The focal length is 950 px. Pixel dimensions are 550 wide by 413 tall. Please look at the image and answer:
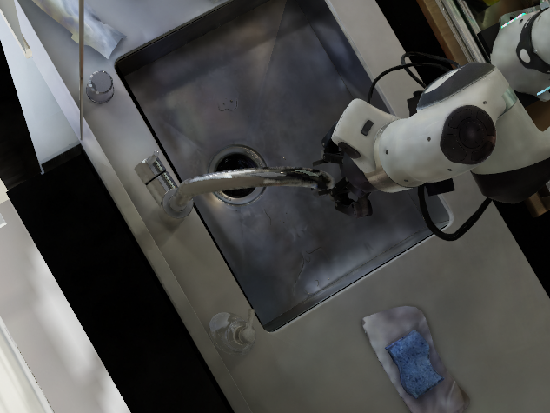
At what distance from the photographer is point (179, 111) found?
6.142ft

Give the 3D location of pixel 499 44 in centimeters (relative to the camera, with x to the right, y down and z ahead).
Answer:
(43.0, -31.0, 183.3)

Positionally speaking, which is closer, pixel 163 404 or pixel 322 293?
pixel 163 404

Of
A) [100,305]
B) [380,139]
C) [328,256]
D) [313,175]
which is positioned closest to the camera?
[380,139]

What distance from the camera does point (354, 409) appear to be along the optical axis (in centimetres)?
171.1

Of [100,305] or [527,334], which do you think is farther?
[527,334]

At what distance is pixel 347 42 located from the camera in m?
1.816

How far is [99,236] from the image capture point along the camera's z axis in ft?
5.428

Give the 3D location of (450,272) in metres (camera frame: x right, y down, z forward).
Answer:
(0.325, 0.122, 1.773)

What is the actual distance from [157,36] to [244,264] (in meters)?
0.475

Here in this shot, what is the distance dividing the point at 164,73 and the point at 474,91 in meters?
0.872

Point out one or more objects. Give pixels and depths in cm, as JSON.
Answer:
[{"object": "blue sponge", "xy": [412, 374], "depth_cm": 171.1}, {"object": "faucet spout", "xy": [311, 179], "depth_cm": 136.1}]

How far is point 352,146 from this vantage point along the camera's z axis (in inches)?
47.01

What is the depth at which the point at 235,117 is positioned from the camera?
6.229 feet

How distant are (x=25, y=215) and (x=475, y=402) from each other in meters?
0.877

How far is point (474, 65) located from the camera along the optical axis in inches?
45.86

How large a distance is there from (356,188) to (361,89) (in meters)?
0.611

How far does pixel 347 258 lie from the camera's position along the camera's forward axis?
190.4cm
